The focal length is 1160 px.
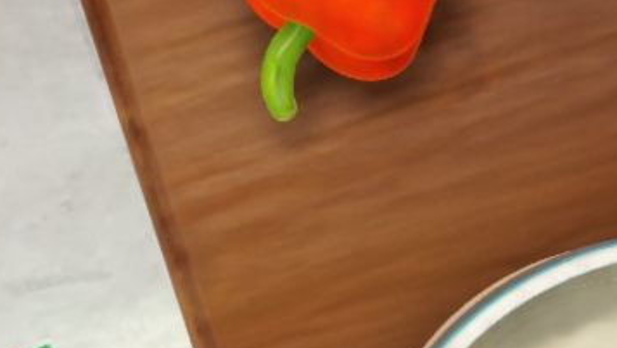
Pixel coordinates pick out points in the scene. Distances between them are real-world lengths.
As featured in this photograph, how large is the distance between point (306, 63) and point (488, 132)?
45 millimetres

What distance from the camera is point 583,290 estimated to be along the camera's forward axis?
26.1 cm

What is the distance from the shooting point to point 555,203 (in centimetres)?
26.6

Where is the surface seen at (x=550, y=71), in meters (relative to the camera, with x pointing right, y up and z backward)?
(0.055, 0.023, -0.267)

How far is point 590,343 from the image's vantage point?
0.261m

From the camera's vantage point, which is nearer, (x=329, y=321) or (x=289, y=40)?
(x=289, y=40)

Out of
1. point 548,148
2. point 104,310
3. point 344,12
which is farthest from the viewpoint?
point 104,310

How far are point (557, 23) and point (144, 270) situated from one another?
79.9cm

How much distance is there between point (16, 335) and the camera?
1036 millimetres

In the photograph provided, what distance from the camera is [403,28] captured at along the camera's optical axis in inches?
9.10

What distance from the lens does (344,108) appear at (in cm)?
27.0

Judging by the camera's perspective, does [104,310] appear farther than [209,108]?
Yes

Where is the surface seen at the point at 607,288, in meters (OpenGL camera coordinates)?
(0.067, -0.026, -0.261)

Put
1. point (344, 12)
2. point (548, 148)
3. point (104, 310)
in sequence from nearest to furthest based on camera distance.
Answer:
point (344, 12) < point (548, 148) < point (104, 310)

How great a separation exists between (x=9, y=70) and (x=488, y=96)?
0.837 metres

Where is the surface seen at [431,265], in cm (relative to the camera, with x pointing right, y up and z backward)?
(2.8, -2.1, -26.7)

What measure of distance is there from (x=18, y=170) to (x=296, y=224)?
0.812m

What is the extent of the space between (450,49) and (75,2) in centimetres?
81.7

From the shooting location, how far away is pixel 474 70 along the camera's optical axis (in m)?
0.268

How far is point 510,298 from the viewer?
0.206 meters

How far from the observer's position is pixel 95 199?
103.4 cm

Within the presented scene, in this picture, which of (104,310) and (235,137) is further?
(104,310)
